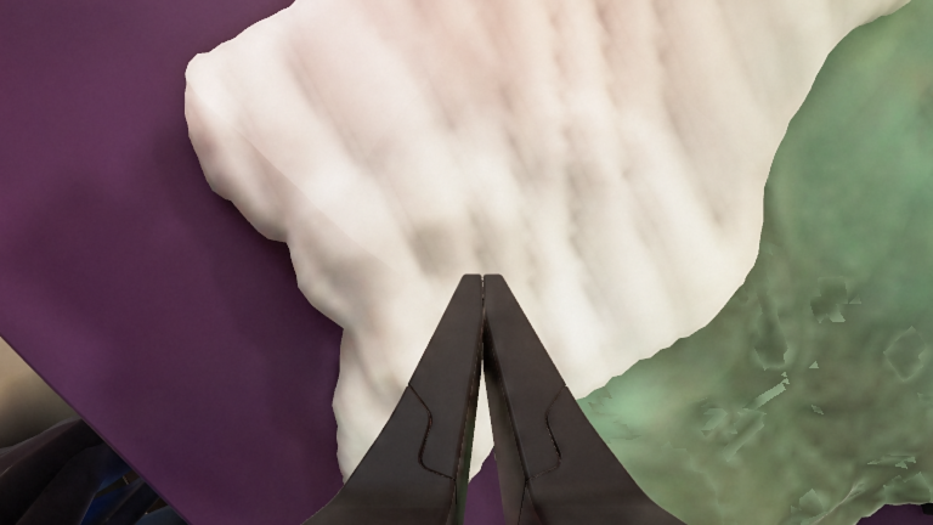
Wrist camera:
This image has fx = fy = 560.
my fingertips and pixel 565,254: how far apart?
About 5.4 in
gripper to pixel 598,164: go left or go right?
Right
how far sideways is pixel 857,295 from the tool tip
7.5 in right
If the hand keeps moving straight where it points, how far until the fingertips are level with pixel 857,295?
About 3.9 in
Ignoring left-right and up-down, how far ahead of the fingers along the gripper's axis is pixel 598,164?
About 4.5 in
